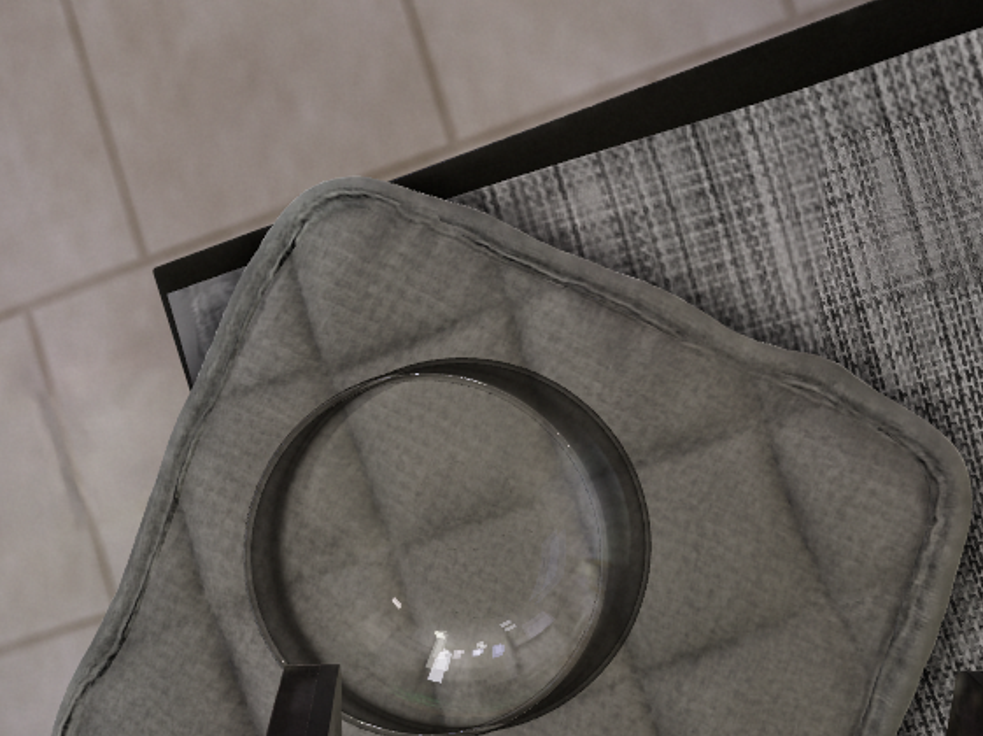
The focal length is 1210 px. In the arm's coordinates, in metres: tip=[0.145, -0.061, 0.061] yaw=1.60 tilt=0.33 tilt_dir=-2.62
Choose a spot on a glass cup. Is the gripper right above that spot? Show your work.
Glass cup: at (375, 540)
Spot straight below the gripper: (612, 632)
Offset right in the image ≈ -0.062 m
Offset up in the image ≈ 0.017 m
Image right, in the arm's axes = (cos(yaw), sin(yaw)) = (cos(1.60), sin(1.60)) = (-0.029, 1.000)
Image up, in the arm's axes = (-sin(yaw), cos(yaw)) = (-1.000, -0.029)
Move = offset right × image right + offset up × image up = -0.062 × (-0.029, 1.000) + 0.017 × (-1.000, -0.029) = (-0.015, -0.062) m
Target = tip + move = (0.145, -0.061) + (-0.015, -0.062) = (0.130, -0.123) m
Length of the move = √((-0.015)² + (-0.062)²) = 0.064 m
Lined up (within 0.02 m)? 0.064 ≥ 0.02, so no
